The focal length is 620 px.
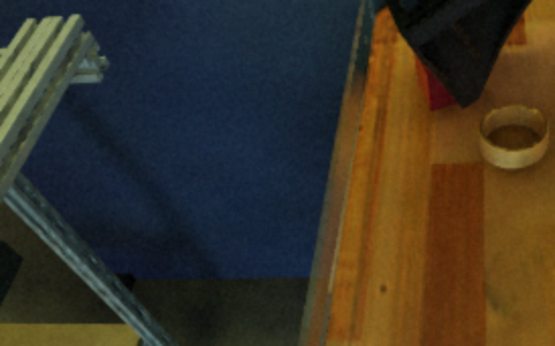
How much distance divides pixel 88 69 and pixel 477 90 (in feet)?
0.883

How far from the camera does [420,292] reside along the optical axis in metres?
0.304

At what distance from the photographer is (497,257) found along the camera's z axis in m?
0.304

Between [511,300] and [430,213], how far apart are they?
0.232 ft

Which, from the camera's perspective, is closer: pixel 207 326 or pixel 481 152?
pixel 481 152

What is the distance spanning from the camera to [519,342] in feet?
0.886

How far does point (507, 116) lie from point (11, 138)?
285 millimetres

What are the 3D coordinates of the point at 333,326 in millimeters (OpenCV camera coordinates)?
(28, 78, 306)

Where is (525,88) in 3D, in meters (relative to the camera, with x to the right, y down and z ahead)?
(0.158, -0.055, 0.382)

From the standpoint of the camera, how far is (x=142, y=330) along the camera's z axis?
0.785 meters

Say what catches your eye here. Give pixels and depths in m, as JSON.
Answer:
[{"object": "tan ring", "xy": [509, 116], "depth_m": 0.359}]

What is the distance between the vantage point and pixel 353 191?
0.363m

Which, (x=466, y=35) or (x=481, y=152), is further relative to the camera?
(x=481, y=152)

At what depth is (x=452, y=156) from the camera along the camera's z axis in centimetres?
36.0

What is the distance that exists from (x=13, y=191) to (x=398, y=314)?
1.352 ft

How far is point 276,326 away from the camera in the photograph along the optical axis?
0.944 m

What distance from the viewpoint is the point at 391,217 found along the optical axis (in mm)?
342
